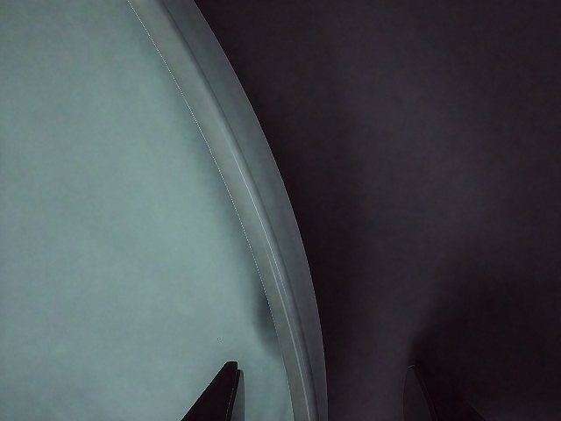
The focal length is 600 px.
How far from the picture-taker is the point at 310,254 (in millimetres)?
98

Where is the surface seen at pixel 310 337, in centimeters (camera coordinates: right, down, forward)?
(0.4, 1.5, 7.1)

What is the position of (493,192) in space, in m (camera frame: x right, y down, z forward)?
(0.028, -0.002, 0.078)

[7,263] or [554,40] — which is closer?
[554,40]

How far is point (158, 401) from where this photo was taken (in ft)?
0.42

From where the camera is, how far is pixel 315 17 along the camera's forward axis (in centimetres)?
8.1

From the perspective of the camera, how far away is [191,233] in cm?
10.3

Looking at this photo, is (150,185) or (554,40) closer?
(554,40)

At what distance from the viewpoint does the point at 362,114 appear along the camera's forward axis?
0.08m

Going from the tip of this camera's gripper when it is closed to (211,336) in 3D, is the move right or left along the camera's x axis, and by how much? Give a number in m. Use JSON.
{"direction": "left", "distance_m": 0.020}

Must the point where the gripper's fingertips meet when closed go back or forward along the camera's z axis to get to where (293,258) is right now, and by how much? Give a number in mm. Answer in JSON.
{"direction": "back", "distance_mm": 27}

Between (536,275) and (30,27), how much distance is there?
89mm

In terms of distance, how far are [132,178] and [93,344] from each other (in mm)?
47

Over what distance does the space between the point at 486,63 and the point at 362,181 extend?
0.078ft

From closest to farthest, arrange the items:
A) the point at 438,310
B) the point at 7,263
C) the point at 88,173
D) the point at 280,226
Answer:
the point at 280,226
the point at 438,310
the point at 88,173
the point at 7,263

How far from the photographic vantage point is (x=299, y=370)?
0.07 metres

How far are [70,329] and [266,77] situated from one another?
0.08 meters

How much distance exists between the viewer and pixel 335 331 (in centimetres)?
10.2

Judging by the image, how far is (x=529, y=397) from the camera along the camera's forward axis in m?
0.09

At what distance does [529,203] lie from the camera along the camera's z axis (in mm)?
77

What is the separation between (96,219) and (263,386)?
44 mm

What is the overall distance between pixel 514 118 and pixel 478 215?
0.01 meters

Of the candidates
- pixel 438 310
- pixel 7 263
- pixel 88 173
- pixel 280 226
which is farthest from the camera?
pixel 7 263

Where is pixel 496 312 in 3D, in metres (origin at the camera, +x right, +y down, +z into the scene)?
(0.030, 0.014, 0.085)

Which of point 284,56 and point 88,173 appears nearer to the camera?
point 284,56

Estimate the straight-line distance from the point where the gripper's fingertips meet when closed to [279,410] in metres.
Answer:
0.01

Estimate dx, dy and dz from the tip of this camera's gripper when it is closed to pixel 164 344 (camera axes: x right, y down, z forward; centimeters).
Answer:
(-3.0, -0.2, 2.4)
